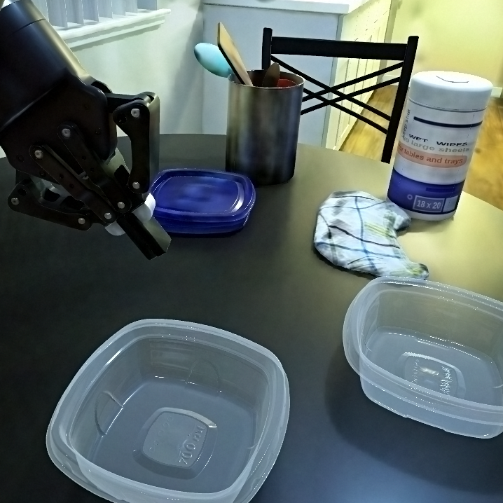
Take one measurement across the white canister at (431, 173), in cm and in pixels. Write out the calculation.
Physical size ≈ 17.4 cm
Opposite edges: (422, 219), (445, 108)
Apparent size = sqrt((445 - 422)^2 + (219 - 108)^2) = 113 px
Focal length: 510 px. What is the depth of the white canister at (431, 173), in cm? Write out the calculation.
Distance from the camera = focal length * physical size / apparent size = 510 * 17.4 / 113 = 78.5 cm
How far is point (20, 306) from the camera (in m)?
0.584
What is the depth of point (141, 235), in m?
0.342
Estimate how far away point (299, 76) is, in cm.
87.5
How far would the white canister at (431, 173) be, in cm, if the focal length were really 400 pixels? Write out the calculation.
Distance from the camera = focal length * physical size / apparent size = 400 * 17.4 / 113 = 61.6 cm
